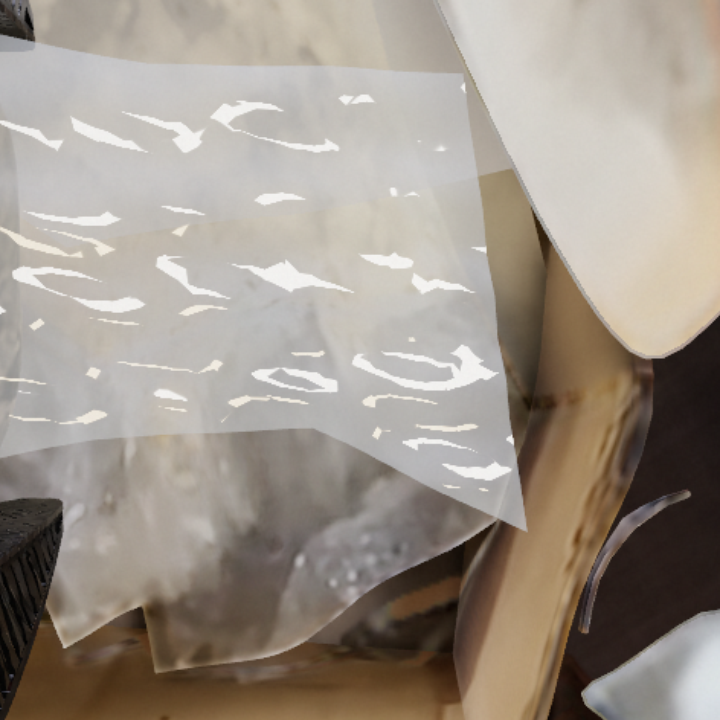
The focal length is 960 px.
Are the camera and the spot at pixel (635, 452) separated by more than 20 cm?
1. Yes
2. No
1
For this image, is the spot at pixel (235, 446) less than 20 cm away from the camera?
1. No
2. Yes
1
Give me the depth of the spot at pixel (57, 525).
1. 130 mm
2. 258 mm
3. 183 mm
3
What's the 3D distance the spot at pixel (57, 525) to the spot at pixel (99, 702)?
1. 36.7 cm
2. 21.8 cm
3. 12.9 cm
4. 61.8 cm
2
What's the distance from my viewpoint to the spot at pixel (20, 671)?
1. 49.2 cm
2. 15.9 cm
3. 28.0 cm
2
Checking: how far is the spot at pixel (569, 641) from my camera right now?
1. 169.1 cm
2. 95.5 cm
2
